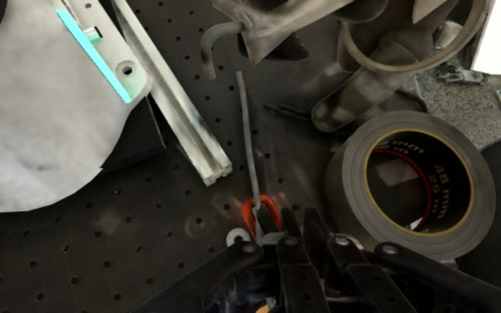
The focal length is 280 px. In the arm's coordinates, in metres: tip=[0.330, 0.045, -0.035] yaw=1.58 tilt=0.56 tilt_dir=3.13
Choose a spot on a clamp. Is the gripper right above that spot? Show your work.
Clamp: pixel (268, 215)
Going straight down, the gripper lands at: (284, 230)
Error right in the picture ≈ -0.013 m
Error up in the picture ≈ 0.009 m
Picture right, in the arm's axes = (cos(yaw), sin(yaw)) = (cos(1.58), sin(1.58)) = (-0.009, 1.000)
Picture up, in the arm's axes = (-sin(yaw), cos(yaw)) = (-1.000, -0.009)
Move = error right × picture right + error up × picture up = -0.013 × (-0.009, 1.000) + 0.009 × (-1.000, -0.009) = (-0.009, -0.013) m
Target = tip + move = (0.330, 0.045) + (-0.009, -0.013) = (0.321, 0.032) m
Length of the move = √((-0.009)² + (-0.013)²) = 0.016 m
Lined up (within 0.02 m)? 0.016 < 0.02, so yes
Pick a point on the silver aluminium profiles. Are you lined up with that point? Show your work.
Silver aluminium profiles: pixel (205, 155)
Going straight down, the gripper lands at: (284, 230)
Error right in the picture ≈ -0.064 m
Error up in the picture ≈ 0.057 m
Picture right, in the arm's axes = (cos(yaw), sin(yaw)) = (cos(1.58), sin(1.58)) = (-0.009, 1.000)
Picture up, in the arm's axes = (-sin(yaw), cos(yaw)) = (-1.000, -0.009)
Move = error right × picture right + error up × picture up = -0.064 × (-0.009, 1.000) + 0.057 × (-1.000, -0.009) = (-0.056, -0.065) m
Target = tip + move = (0.330, 0.045) + (-0.056, -0.065) = (0.274, -0.020) m
Length of the move = √((-0.056)² + (-0.065)²) = 0.086 m
Lined up (within 0.02 m)? 0.086 ≥ 0.02, so no
